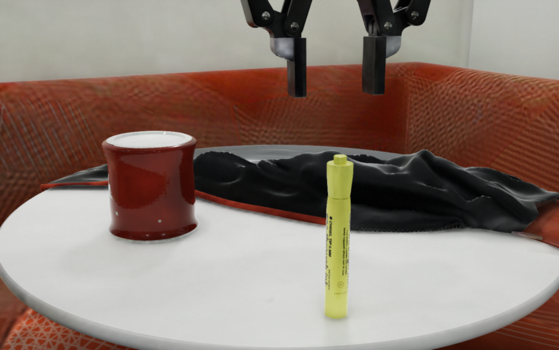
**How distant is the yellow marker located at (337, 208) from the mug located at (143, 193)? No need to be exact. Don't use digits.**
Twenty-three centimetres.

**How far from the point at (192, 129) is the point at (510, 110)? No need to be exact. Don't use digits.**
Seventy-five centimetres.

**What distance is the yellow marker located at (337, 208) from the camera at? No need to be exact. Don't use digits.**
Forty-one centimetres.

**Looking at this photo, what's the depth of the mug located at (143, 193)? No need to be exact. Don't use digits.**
Fifty-six centimetres.

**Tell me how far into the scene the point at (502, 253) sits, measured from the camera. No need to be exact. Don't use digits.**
Fifty-five centimetres.

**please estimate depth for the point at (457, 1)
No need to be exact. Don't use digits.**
One hundred eighty-six centimetres.

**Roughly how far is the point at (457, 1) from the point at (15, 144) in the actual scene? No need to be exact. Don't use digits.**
One hundred thirty-six centimetres.

